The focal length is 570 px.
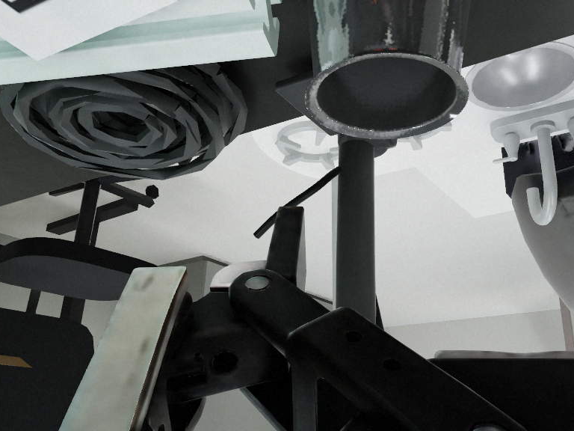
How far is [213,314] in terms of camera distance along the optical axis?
11.6 centimetres

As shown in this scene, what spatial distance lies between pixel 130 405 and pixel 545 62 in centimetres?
88.1

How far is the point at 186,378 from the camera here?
11.6 centimetres

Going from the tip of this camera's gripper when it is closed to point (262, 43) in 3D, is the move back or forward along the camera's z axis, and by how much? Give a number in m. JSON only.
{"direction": "forward", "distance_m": 0.020}

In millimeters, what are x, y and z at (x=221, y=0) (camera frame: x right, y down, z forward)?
(-19, -64, 170)

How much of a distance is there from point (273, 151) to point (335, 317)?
0.944m

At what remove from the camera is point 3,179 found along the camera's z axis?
0.447 m

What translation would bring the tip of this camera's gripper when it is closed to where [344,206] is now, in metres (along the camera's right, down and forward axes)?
(-0.017, -0.006, 0.141)

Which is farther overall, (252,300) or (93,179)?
(93,179)

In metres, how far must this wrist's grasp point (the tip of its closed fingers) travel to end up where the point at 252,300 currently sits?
0.081

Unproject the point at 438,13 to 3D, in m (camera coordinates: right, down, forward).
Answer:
(0.047, -0.062, 0.171)

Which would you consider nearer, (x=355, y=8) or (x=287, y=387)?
(x=287, y=387)

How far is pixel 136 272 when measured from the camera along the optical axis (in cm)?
11.4

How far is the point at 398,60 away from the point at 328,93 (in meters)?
0.038

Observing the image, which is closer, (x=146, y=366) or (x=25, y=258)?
(x=146, y=366)

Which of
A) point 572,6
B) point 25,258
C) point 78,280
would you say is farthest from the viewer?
point 78,280

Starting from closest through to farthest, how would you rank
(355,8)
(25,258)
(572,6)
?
1. (355,8)
2. (572,6)
3. (25,258)

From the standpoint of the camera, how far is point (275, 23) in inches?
7.72

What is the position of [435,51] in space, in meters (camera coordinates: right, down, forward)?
(0.045, -0.050, 0.169)

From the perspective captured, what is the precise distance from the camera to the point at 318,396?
0.095m

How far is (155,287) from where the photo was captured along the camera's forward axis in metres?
0.108

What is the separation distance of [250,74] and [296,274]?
193 millimetres

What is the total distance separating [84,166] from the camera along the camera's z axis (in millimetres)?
341

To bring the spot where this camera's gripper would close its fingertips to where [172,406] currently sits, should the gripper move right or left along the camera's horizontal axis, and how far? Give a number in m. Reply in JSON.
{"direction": "left", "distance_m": 0.071}

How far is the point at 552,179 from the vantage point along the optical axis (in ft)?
2.724

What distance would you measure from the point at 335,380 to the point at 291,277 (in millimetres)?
38

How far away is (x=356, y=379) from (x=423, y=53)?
11.5 centimetres
